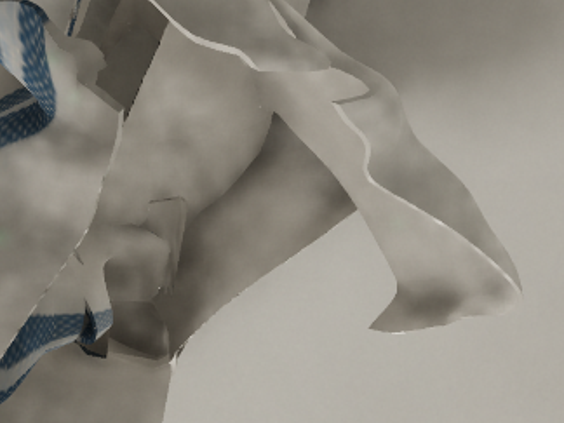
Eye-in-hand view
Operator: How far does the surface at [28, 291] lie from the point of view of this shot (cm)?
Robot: Approximately 17.6 cm.
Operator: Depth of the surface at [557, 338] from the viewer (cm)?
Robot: I'd estimate 42.1 cm.
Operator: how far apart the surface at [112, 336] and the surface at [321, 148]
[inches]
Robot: ~4.9 in
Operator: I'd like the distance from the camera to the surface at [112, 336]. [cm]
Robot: Close to 36.6 cm.
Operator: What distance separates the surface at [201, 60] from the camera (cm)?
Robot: The surface at [201, 60] sits about 27.4 cm away.
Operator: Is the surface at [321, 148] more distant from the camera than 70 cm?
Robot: no
